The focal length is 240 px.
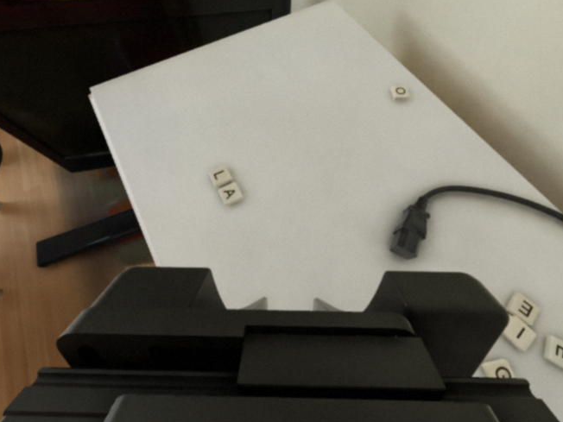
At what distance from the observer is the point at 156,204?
0.234 m

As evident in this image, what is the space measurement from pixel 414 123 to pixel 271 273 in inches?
9.10

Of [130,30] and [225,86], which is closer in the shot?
[225,86]

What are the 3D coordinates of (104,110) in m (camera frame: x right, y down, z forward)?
(-0.202, -0.116, 0.273)

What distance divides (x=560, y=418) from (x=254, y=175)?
30.8 cm

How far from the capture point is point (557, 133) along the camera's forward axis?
264mm

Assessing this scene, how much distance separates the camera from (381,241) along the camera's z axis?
221 mm

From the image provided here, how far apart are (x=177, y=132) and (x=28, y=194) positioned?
1040mm

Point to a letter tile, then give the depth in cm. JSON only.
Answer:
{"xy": [229, 194], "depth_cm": 23.2}

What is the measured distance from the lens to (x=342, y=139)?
260mm

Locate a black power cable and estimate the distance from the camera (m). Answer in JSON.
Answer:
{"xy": [409, 229], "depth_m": 0.203}

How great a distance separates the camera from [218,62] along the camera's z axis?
300 mm

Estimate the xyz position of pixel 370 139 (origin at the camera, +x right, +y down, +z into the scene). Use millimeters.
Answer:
(98, -80, 260)

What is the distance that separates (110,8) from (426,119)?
1.940ft

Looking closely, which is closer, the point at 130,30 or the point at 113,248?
the point at 130,30

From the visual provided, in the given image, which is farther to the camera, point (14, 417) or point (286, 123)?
point (286, 123)

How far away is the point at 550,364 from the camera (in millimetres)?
188

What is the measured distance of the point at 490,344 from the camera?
48mm

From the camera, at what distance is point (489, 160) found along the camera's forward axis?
25.1 centimetres
